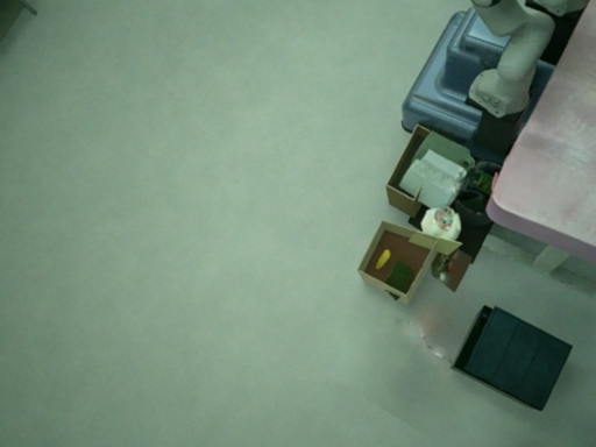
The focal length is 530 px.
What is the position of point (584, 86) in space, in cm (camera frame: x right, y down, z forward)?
(110.6, -52.7, 204.3)

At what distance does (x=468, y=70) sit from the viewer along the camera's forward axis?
7.607ft

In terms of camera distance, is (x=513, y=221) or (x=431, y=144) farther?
(x=431, y=144)

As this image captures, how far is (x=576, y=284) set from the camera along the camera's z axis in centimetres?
250.3

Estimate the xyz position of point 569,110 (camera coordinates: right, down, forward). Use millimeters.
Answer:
(1041, -435, 2031)

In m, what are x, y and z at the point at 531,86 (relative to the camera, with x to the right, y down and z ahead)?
(0.908, -0.532, 2.063)

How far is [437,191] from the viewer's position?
247.4 cm

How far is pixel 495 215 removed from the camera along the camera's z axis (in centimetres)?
209.8

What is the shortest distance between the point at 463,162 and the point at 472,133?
149 millimetres

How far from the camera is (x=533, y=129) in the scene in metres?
2.04

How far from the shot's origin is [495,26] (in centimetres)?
166.6

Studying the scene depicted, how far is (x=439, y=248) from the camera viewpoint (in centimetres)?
250.8

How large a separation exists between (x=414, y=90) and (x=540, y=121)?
700 mm

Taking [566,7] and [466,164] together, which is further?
[466,164]

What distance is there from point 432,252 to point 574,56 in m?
0.98

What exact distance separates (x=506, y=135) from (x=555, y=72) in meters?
0.29

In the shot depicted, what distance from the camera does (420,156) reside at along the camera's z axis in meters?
2.55

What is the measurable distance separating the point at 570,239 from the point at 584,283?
0.71 metres

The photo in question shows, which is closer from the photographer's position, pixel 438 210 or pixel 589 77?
pixel 589 77

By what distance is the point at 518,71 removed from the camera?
67.22 inches

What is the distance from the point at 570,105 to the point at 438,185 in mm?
640

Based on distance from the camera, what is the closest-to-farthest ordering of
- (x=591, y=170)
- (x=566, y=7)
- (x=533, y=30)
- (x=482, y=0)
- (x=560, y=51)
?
(x=482, y=0)
(x=533, y=30)
(x=591, y=170)
(x=566, y=7)
(x=560, y=51)

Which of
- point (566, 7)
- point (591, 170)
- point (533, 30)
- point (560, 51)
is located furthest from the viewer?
point (560, 51)
